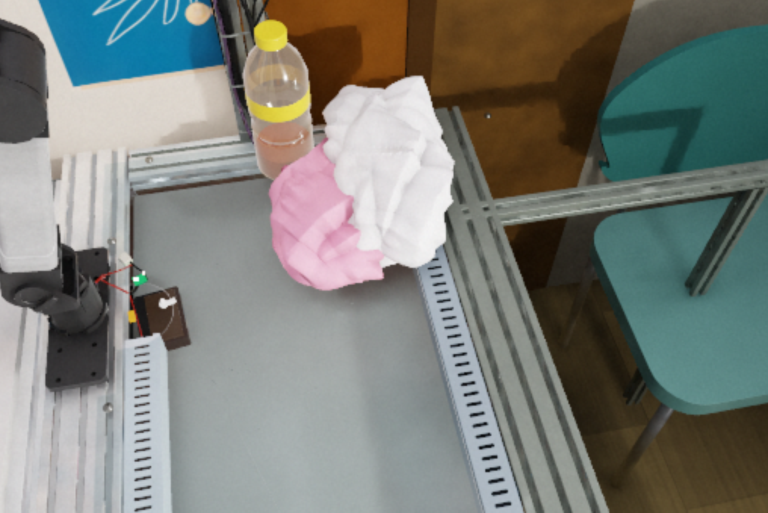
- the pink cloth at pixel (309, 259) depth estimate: 97.8 centimeters.
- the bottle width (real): 8.3 centimeters.
